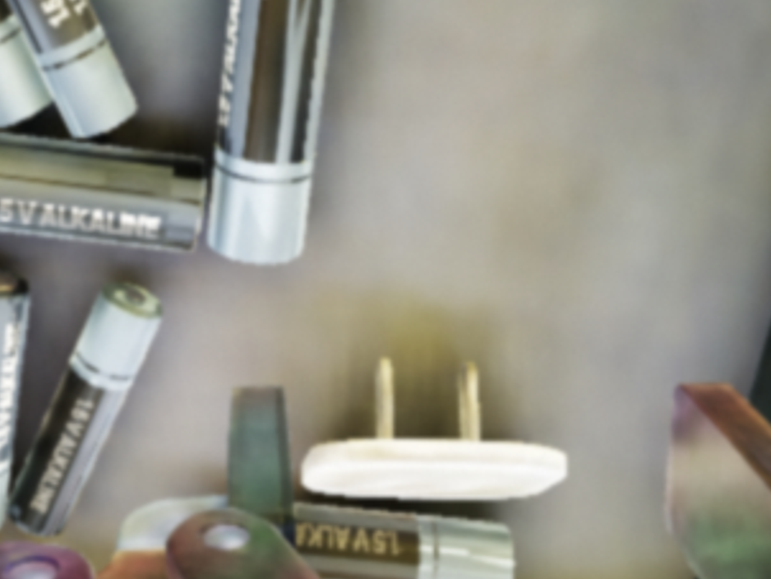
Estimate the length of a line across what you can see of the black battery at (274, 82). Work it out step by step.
True size: about 1.3 cm
Edge pixels: (225, 76), (321, 88)
Size in the image = sqrt((321 - 225)^2 + (88 - 76)^2) = 97 px
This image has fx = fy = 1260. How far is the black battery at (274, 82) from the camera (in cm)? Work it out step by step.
Distance from the camera = focal length * true size / size in the image = 1260 * 1.3 / 97 = 16.9 cm
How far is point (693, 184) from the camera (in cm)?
19.1
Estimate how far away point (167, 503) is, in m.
0.140
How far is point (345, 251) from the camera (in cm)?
19.5
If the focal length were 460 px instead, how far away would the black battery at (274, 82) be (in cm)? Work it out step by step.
Distance from the camera = focal length * true size / size in the image = 460 * 1.3 / 97 = 6.2 cm
